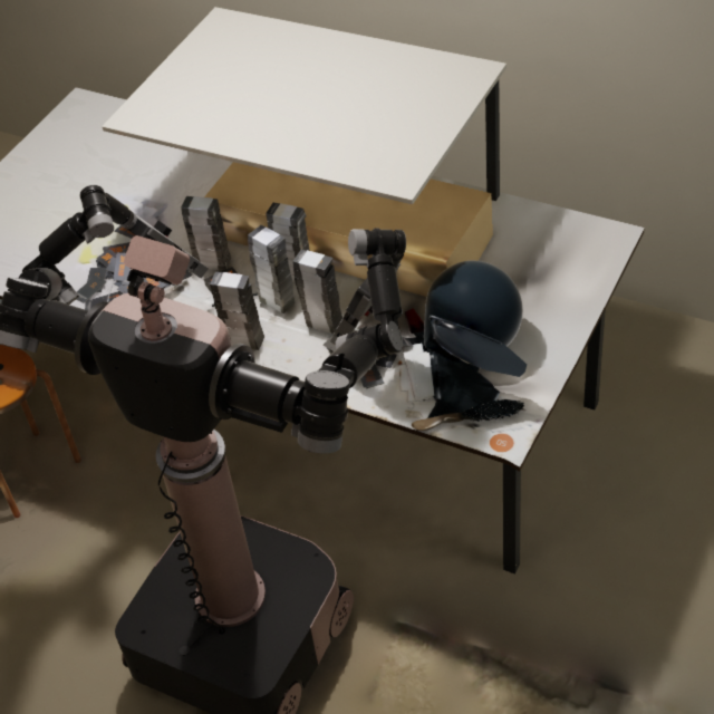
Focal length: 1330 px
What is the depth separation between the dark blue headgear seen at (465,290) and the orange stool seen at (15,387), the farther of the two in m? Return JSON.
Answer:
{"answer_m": 0.62}
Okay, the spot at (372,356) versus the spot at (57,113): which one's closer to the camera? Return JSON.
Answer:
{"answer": "spot at (372,356)"}
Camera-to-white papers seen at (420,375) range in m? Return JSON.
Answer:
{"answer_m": 3.41}
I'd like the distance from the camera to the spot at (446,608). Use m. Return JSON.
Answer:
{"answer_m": 3.81}
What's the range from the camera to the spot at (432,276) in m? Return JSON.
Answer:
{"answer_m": 3.56}
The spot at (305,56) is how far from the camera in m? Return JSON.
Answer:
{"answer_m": 3.65}
